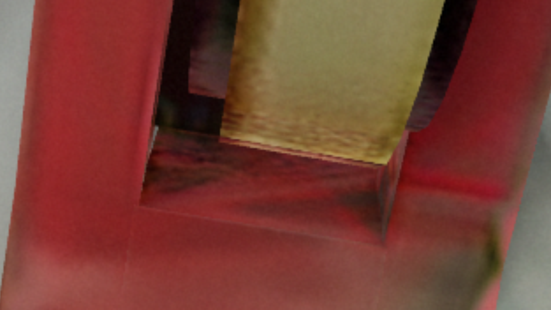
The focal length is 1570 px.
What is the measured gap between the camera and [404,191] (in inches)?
7.40

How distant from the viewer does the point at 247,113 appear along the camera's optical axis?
149 millimetres

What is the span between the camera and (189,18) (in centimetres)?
22.4

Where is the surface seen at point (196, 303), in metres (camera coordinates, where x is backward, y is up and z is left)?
(-0.193, -0.018, 0.010)

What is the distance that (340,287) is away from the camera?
0.194 m

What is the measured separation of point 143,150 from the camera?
187mm

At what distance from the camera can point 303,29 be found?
13.7 centimetres

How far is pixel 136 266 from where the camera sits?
193 mm

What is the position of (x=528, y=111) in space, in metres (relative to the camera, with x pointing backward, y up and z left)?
(-0.180, 0.005, -0.029)

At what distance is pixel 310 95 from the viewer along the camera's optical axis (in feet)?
0.474

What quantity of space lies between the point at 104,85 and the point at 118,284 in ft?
0.087

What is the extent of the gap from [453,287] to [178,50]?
2.22 inches

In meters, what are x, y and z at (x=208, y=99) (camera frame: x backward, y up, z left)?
(-0.225, 0.008, 0.010)

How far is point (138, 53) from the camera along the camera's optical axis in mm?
179
